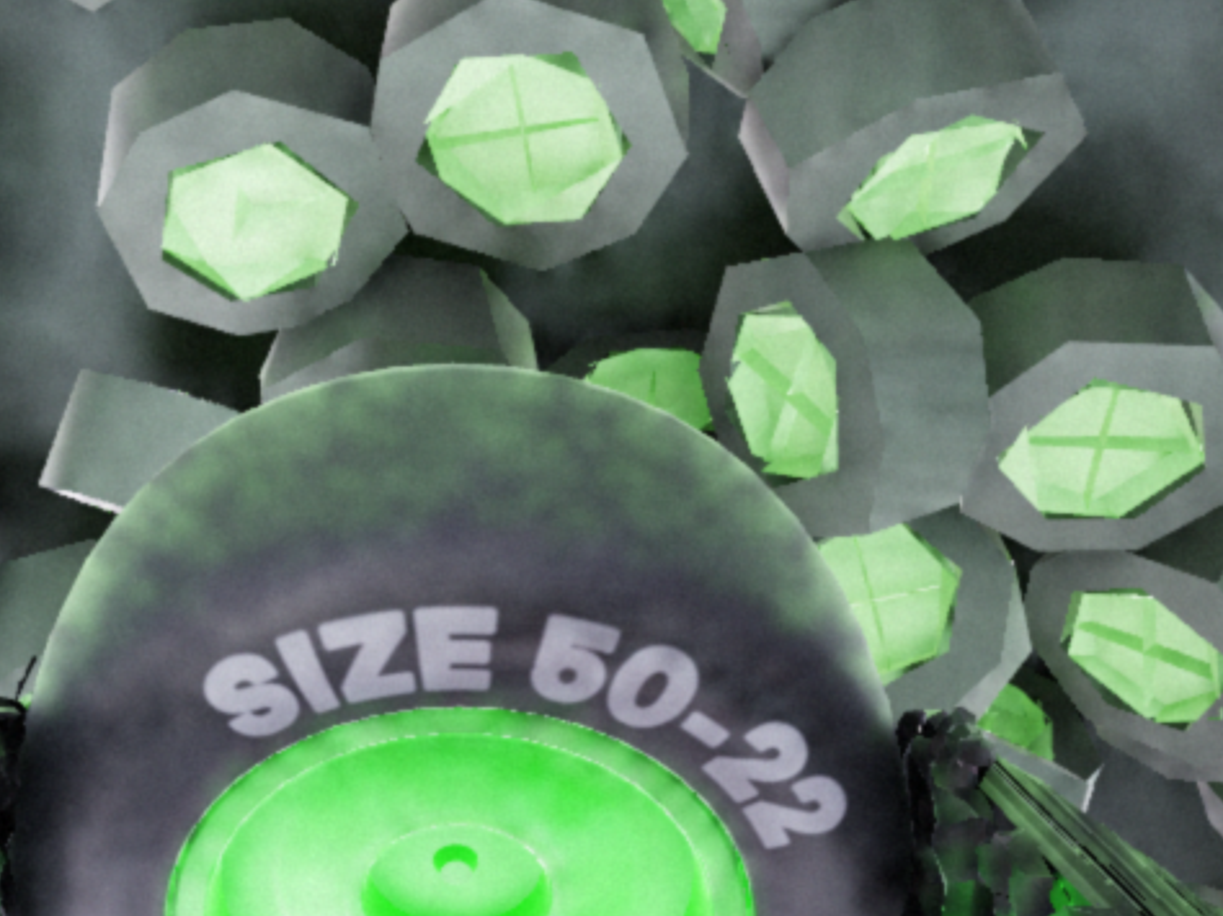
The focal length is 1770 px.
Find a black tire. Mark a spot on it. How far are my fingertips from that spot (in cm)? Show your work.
Where the fingertips would meet: at (456, 800), depth ≈ 10.2 cm
Black tire: at (429, 579), depth ≈ 8.4 cm
Ahead = object depth - fingertip depth = 8.4 - 10.2 = -1.8 cm
Right of the fingertips ≈ -0.2 cm
Down from the fingertips ≈ -1.4 cm
Distance = sqrt(ahead^2 + right^2 + down^2) = sqrt((-1.8)^2 + (-0.2)^2 + (-1.4)^2) = 2.3 cm
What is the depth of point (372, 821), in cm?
9.6
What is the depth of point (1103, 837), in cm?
8.1
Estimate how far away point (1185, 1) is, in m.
0.303
